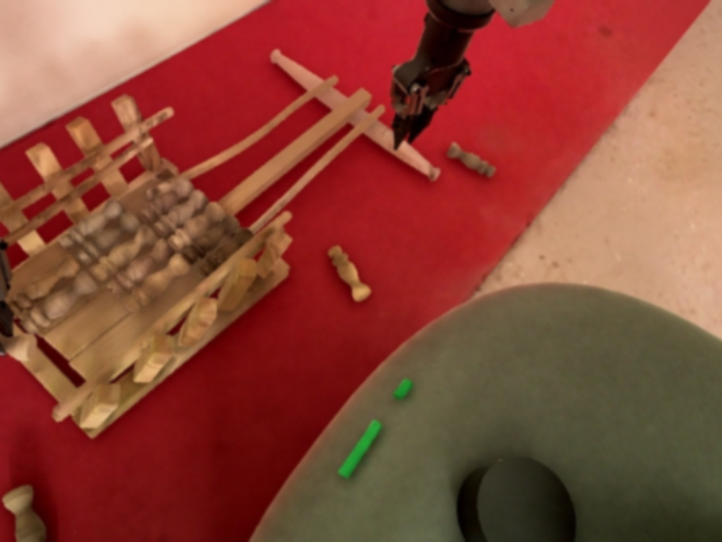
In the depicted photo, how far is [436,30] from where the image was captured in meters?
0.52

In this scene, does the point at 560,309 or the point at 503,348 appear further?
the point at 560,309

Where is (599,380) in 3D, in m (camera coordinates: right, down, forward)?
(0.172, 0.079, 0.388)

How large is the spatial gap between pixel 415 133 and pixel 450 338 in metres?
0.34

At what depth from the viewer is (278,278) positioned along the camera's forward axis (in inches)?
24.40

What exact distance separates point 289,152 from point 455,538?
514 millimetres

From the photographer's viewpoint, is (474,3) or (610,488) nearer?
(610,488)

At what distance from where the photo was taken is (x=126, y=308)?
1.777 feet

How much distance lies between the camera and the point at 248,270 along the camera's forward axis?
505 mm

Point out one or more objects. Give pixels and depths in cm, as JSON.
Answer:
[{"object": "wooden cart", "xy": [123, 335], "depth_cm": 52.9}, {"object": "turned wooden spindle", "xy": [472, 163], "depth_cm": 78.5}]

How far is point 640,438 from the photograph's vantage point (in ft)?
1.22

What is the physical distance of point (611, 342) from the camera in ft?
1.34

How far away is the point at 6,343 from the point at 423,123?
48.6 cm

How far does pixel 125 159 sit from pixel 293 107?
234 millimetres

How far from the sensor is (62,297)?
51.1 cm

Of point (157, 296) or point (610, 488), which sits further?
point (157, 296)

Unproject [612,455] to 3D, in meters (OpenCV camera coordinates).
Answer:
(0.168, 0.123, 0.359)

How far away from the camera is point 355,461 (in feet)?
1.12
